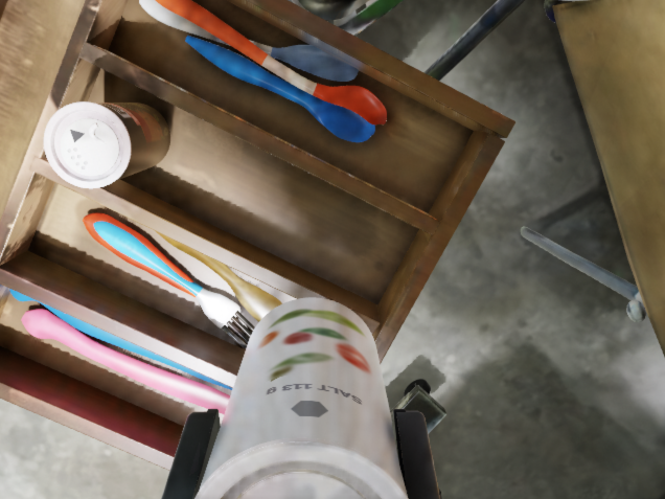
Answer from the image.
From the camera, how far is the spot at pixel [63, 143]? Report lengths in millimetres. 309
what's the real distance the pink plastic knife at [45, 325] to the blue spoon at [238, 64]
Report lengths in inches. 8.3
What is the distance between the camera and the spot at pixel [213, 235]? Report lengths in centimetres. 38.3
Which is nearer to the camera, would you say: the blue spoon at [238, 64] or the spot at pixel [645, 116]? blue spoon at [238, 64]
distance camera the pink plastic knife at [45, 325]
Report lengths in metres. 0.412
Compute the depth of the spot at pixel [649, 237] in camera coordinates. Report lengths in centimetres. 63.9
